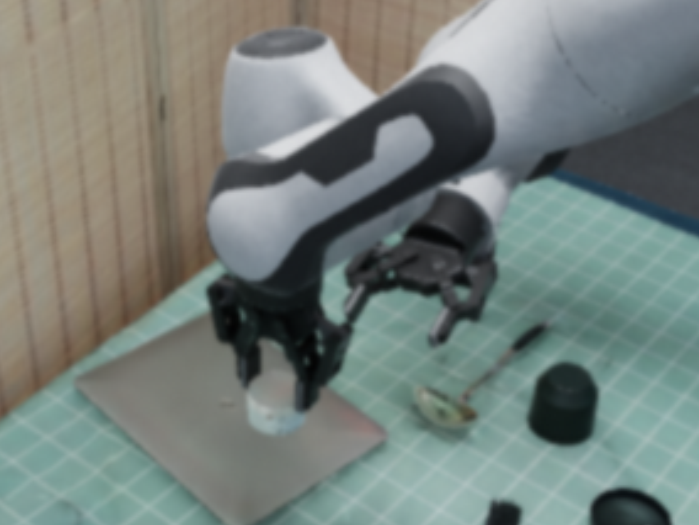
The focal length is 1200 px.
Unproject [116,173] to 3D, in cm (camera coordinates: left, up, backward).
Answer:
(30.3, 11.5, -158.1)

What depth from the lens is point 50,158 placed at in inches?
56.79

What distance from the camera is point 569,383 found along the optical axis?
4.262ft

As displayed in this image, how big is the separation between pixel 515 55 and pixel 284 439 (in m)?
0.715

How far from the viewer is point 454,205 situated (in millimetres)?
1235

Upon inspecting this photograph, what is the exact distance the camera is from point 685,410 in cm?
137.2

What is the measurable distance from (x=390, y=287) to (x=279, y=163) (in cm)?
48.8

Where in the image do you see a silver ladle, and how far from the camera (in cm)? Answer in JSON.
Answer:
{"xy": [441, 410], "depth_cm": 128.5}

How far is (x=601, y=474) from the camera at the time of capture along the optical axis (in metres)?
1.281

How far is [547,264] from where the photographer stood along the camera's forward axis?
160.3 centimetres

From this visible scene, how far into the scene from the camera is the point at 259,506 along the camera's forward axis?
3.968 feet

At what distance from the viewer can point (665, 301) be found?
60.84 inches

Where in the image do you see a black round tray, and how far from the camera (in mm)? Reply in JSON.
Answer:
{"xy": [623, 501], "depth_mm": 1245}

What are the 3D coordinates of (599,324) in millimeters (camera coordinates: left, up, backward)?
(-315, -78, -1501)

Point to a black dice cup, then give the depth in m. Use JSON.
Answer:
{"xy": [572, 410], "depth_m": 1.290}
